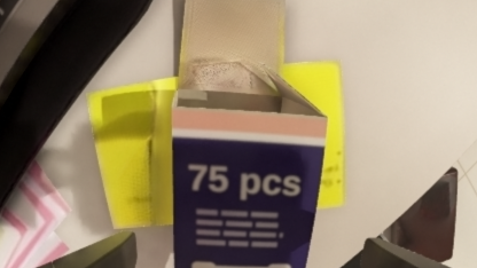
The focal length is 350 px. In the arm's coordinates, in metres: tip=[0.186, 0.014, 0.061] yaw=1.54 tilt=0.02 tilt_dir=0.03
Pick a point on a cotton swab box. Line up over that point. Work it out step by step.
Cotton swab box: at (240, 238)
Going straight down, the gripper lands at: (249, 227)
Gap right in the image ≈ -0.003 m
Gap up in the image ≈ -0.004 m
Image right, in the arm's axes = (cos(yaw), sin(yaw)) = (cos(1.54), sin(1.54)) = (0.031, 1.000)
Image up, in the arm's axes = (-sin(yaw), cos(yaw)) = (-1.000, 0.031)
Move = gap right · image right + gap up · image up = -0.003 · (0.031, 1.000) + (-0.004) · (-1.000, 0.031) = (0.004, -0.003) m
New position = tip + move = (0.186, 0.014) + (0.004, -0.003) = (0.190, 0.011) m
Length of the move = √(0.004² + (-0.003)²) = 0.005 m
Lined up before the move (within 0.02 m)? 0.005 < 0.02, so yes
